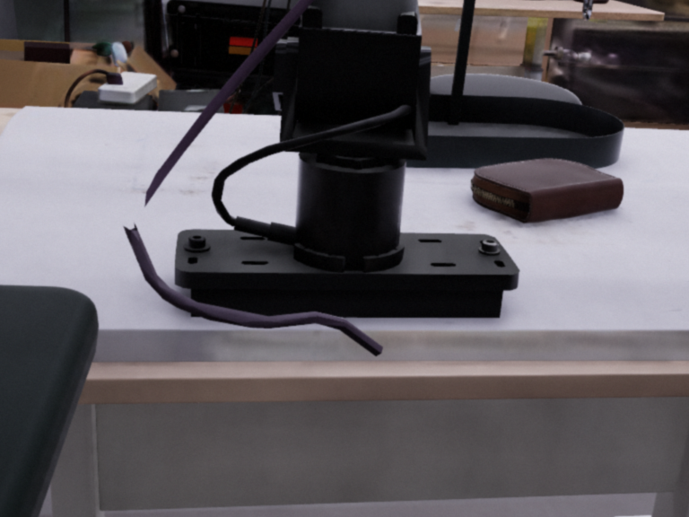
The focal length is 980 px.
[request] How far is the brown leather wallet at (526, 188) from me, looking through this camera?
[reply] 73.3 cm
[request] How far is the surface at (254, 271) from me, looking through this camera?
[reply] 54.6 cm
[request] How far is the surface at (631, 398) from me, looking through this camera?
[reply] 109.3 cm
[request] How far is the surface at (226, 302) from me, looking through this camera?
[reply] 55.2 cm
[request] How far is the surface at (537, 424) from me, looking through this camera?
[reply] 109.1 cm
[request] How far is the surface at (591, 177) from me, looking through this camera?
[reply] 77.5 cm
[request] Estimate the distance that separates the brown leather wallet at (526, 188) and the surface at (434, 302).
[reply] 20.2 cm
